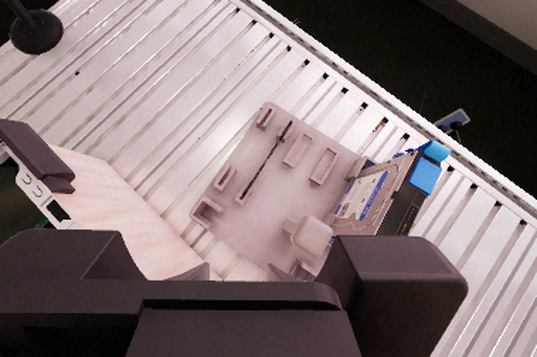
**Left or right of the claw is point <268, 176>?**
I'm going with right.

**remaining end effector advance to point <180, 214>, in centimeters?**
Looks like 18.5 centimeters.

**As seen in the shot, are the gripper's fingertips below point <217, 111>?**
Yes.

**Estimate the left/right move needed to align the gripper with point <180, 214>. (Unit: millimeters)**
It comes to 95 millimeters left.

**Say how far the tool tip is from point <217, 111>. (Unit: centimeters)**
Close to 28.9 centimeters.

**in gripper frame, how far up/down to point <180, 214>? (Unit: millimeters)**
The TCP, moving up or down in the gripper's frame to center on point <180, 214>, needs to go 112 millimeters down.

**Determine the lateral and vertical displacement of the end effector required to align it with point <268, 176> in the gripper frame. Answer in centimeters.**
The gripper should go 3.5 centimeters right and 6.6 centimeters down.

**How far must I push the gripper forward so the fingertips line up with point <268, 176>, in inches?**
Still 8.5 inches.

